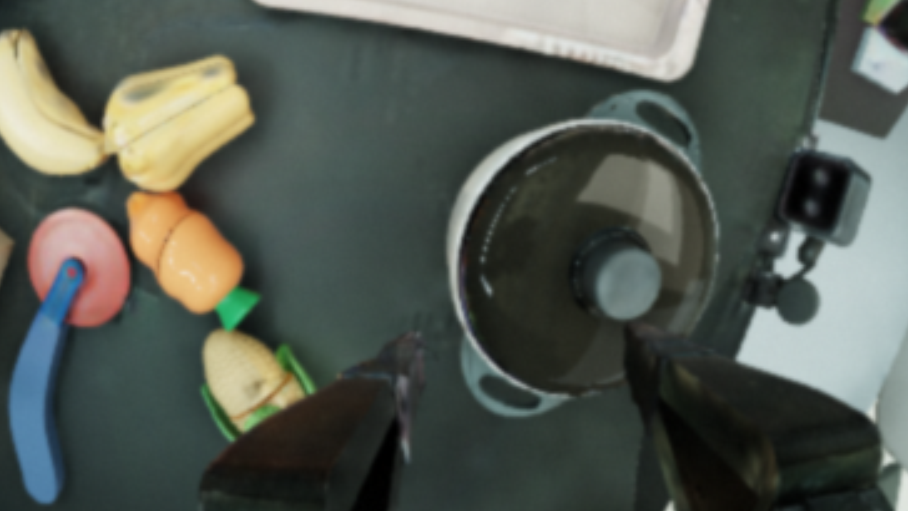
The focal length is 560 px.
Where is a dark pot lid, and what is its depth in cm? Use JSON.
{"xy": [545, 295], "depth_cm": 20.5}
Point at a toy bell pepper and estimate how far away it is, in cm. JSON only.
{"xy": [160, 165], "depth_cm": 18.3}
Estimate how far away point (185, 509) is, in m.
0.273
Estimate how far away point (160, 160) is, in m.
0.182
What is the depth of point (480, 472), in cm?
30.5
